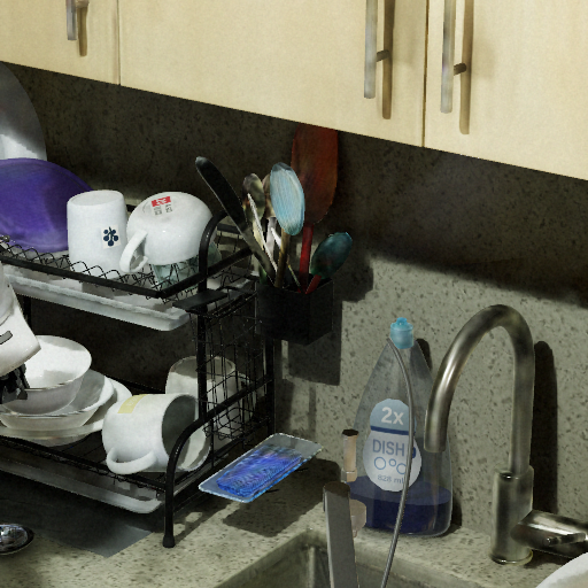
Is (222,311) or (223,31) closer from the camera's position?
(223,31)

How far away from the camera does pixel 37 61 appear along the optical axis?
7.446 ft

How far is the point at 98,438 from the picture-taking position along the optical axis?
8.545 ft

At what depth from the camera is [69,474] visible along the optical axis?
2.507 meters

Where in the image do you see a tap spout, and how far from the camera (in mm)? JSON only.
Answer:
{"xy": [432, 435], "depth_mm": 2139}

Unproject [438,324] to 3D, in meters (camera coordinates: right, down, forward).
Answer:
(0.176, 0.037, 2.392)

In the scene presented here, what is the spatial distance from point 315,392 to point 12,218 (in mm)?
448

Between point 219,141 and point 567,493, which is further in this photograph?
point 219,141

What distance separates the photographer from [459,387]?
2.399m

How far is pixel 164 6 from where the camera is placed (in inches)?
83.97

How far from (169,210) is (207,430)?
28.4cm

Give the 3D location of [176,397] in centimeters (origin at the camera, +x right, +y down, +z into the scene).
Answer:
(-14.4, 12.7, 239.5)

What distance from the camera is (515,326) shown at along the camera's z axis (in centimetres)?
223.1

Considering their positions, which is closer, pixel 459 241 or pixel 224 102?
pixel 224 102

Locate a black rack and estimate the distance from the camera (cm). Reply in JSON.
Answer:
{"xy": [149, 494], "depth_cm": 246.3}

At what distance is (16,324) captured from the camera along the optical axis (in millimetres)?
2306

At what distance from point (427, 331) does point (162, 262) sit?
0.337m

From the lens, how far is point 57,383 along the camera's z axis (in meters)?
2.607

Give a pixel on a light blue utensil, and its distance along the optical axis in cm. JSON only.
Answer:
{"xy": [285, 187], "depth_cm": 226.1}

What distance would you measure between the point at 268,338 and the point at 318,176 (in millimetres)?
239

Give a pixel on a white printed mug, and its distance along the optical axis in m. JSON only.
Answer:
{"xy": [162, 234], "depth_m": 2.339}
